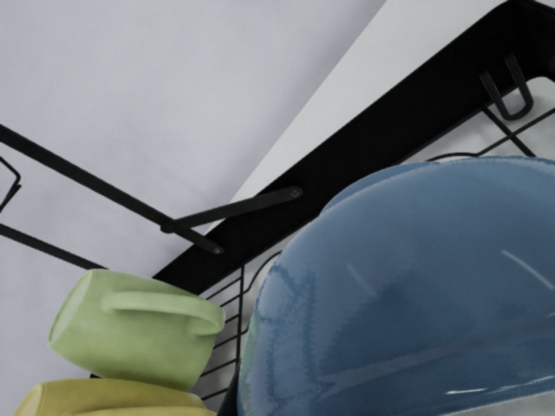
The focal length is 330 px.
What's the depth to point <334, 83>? From the lens, point <334, 83> is about 40.8cm away.
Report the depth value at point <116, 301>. The range from the camera to point <116, 301> is 22.3cm.
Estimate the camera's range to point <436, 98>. Relative to the camera, point <436, 98> sits at a depth of 19.4cm.
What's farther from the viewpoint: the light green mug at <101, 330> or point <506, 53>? Seen from the camera, of the light green mug at <101, 330> and point <506, 53> the further one is the light green mug at <101, 330>.
